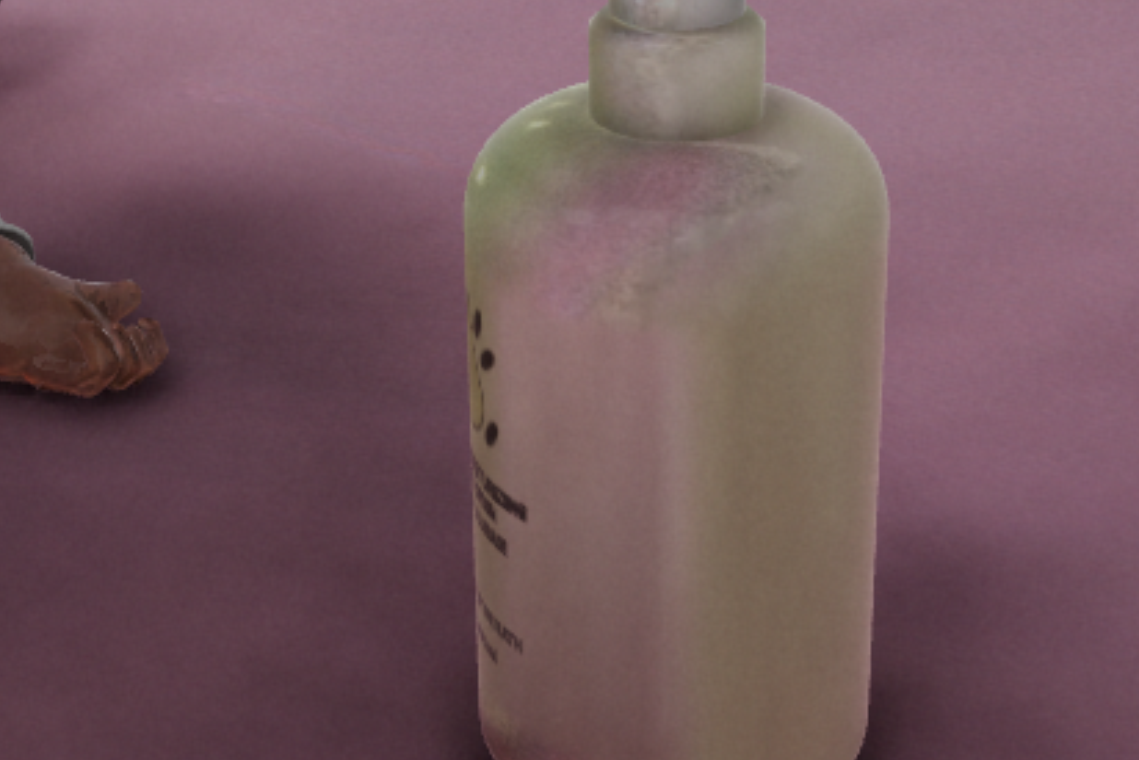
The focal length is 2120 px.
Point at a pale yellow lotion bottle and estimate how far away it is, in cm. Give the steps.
Location: (678, 391)
Endpoints: (467, 330), (884, 330)
Apparent size = 884 - 467 = 417 px
True size ≈ 7.7 cm
Distance = focal length · true size / apparent size = 2120 · 7.7 / 417 = 39.1 cm
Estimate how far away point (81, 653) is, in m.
0.47
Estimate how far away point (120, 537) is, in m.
0.51
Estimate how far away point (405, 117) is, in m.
0.78
